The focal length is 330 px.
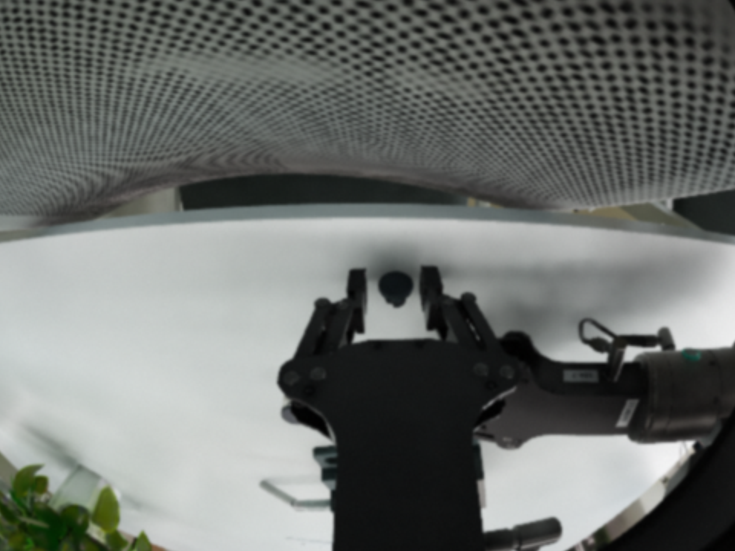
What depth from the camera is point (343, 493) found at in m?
0.082

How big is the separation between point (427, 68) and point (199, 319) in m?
0.205

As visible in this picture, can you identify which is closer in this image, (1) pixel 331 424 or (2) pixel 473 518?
(2) pixel 473 518

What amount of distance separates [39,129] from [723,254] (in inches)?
18.10

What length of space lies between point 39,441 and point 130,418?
21.24 inches

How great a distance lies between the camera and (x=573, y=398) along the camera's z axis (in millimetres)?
146

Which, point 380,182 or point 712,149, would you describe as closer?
point 712,149

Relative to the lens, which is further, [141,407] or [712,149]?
[141,407]

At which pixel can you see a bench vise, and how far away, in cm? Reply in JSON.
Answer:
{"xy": [322, 453], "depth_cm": 26.8}

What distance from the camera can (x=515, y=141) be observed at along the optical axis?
9.9 cm

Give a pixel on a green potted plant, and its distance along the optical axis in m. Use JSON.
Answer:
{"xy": [86, 504], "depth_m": 0.356}

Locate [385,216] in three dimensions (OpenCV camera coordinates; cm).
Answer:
(0.9, -3.1, 17.1)

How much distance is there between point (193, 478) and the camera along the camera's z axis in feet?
1.129

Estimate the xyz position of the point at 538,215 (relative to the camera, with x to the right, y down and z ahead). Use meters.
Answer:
(0.103, -0.037, 0.181)

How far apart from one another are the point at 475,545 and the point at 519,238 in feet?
0.504

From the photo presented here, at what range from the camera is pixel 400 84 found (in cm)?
8.2

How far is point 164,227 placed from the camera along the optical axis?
0.175 m

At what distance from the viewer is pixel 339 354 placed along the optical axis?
12.3 centimetres

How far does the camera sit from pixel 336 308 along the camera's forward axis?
14.8 centimetres

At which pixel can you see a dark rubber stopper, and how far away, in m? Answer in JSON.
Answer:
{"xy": [392, 282], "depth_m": 0.179}
